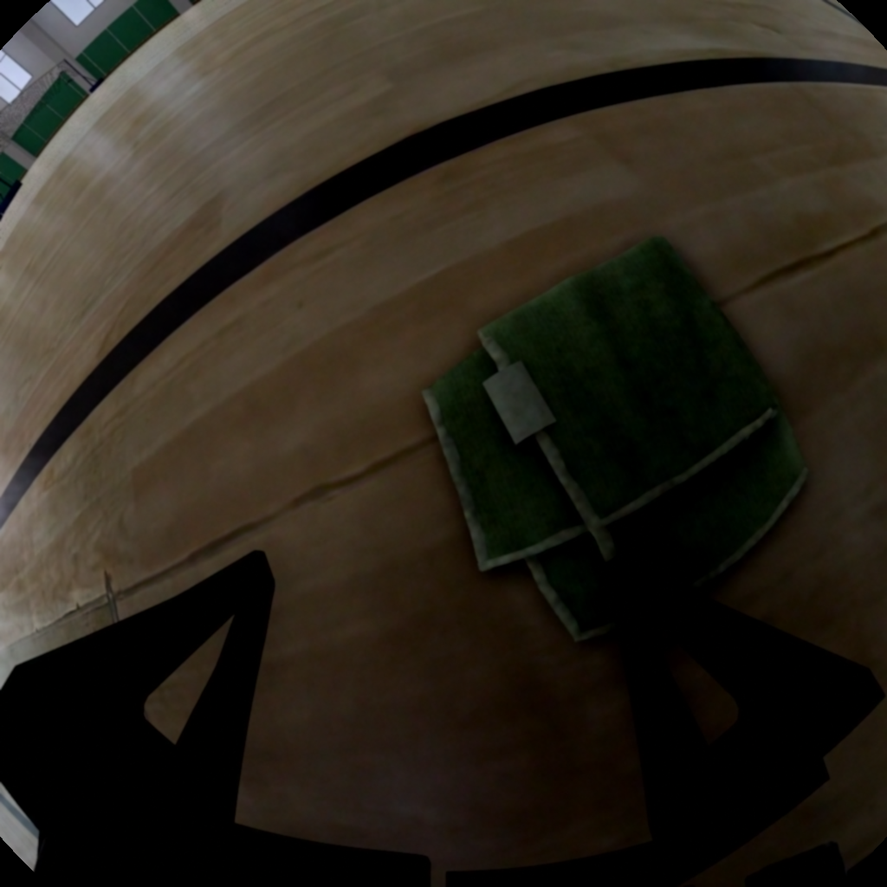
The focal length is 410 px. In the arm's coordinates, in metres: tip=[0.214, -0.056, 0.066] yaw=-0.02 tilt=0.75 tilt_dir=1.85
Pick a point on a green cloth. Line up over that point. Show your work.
Green cloth: at (599, 457)
Spot straight below the gripper: (461, 568)
Offset right in the picture ≈ 0.045 m
Offset up in the picture ≈ 0.033 m
Picture right, in the arm's axes = (cos(yaw), sin(yaw)) = (cos(-0.02), sin(-0.02)) = (1.000, -0.020)
Picture up, in the arm's axes = (-sin(yaw), cos(yaw)) = (0.020, 1.000)
Move = offset right × picture right + offset up × picture up = 0.045 × (1.000, -0.020) + 0.033 × (0.020, 1.000) = (0.046, 0.032) m
Goal = tip + move = (0.214, -0.056) + (0.046, 0.032) = (0.260, -0.024) m
Distance to move = √(0.046² + 0.032²) = 0.056 m
Lined up to begin with (within 0.02 m)? 0.056 ≥ 0.02, so no
